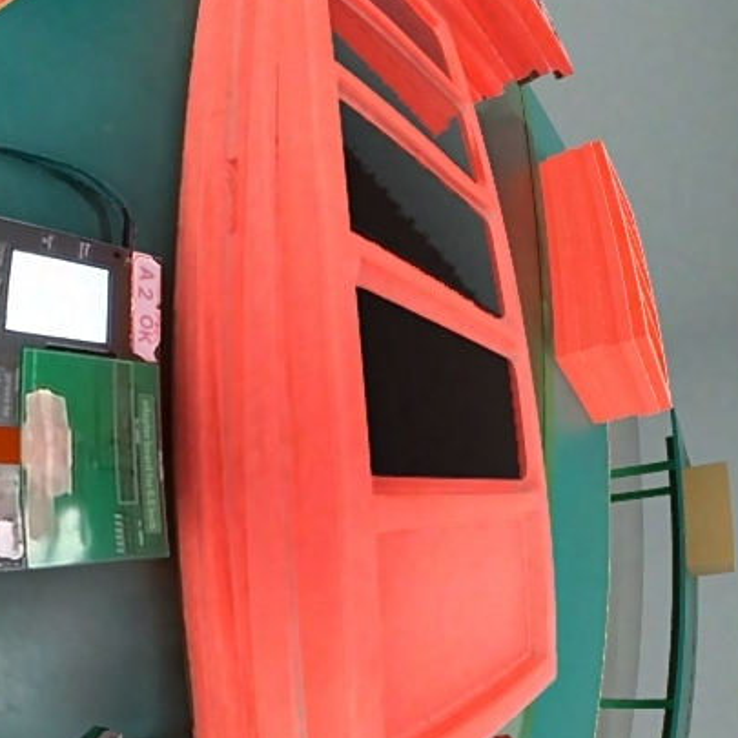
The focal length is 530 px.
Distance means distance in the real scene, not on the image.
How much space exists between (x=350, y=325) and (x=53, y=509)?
124mm

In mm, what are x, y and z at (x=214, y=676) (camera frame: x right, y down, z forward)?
(-65, 131, 194)

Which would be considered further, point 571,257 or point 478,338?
point 571,257

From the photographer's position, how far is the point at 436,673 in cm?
20.9

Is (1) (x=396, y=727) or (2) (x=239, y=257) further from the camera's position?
(2) (x=239, y=257)

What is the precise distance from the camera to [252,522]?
18.3 cm

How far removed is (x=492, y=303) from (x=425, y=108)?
138 millimetres

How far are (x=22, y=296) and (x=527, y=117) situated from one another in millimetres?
1147

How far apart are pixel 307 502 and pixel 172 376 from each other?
4.18 inches

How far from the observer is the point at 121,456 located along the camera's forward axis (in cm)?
17.8

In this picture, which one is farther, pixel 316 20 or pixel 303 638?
pixel 316 20

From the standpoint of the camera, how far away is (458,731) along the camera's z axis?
7.59 inches

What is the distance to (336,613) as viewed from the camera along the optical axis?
0.513 feet

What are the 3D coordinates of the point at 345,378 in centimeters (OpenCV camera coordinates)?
(-0.8, 0.3, 18.5)

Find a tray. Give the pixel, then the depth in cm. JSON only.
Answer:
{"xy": [589, 259], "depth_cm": 77.7}

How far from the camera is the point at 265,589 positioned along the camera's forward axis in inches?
6.81

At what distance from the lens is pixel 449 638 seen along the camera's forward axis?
0.22 meters

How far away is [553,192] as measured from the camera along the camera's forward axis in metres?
0.91
